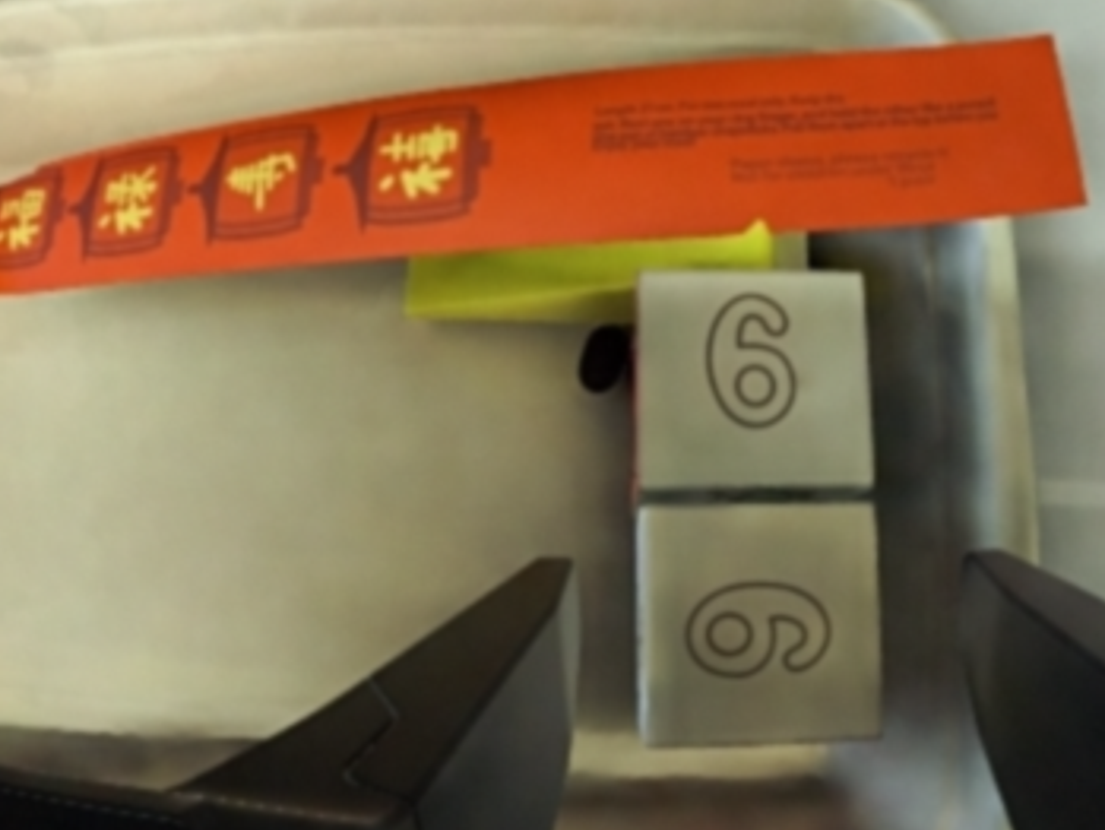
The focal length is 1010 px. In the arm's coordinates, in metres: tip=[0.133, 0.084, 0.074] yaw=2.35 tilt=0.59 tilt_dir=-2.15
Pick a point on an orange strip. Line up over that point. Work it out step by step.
Orange strip: at (919, 159)
Where the gripper would land: (777, 605)
Gap right in the picture ~ 0.023 m
Gap up in the picture ~ 0.060 m
Picture right, in the arm's axes = (cos(yaw), sin(yaw)) = (cos(2.35), sin(2.35)) = (-0.703, 0.711)
Picture up, in the arm's axes = (-sin(yaw), cos(yaw)) = (-0.711, -0.703)
Move = gap right * picture right + gap up * picture up = 0.023 * (-0.703, 0.711) + 0.060 * (-0.711, -0.703) = (-0.059, -0.026) m
Goal = tip + move = (0.133, 0.084) + (-0.059, -0.026) = (0.074, 0.058) m
Length of the move = sqrt((-0.059)**2 + (-0.026)**2) = 0.064 m
Lined up before moving (within 0.02 m)? 0.064 >= 0.02, so no
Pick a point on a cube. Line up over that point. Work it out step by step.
Cube: at (710, 638)
Where the gripper would land: (777, 605)
Gap right in the picture ~ -0.008 m
Gap up in the picture ~ -0.004 m
Picture right, in the arm's axes = (cos(yaw), sin(yaw)) = (cos(2.35), sin(2.35)) = (-0.703, 0.711)
Picture up, in the arm's axes = (-sin(yaw), cos(yaw)) = (-0.711, -0.703)
Move = gap right * picture right + gap up * picture up = -0.008 * (-0.703, 0.711) + (-0.004) * (-0.711, -0.703) = (0.008, -0.003) m
Goal = tip + move = (0.133, 0.084) + (0.008, -0.003) = (0.141, 0.081) m
Length of the move = sqrt(0.008**2 + (-0.003)**2) = 0.009 m
Lined up before moving (within 0.02 m)? 0.009 < 0.02, so yes
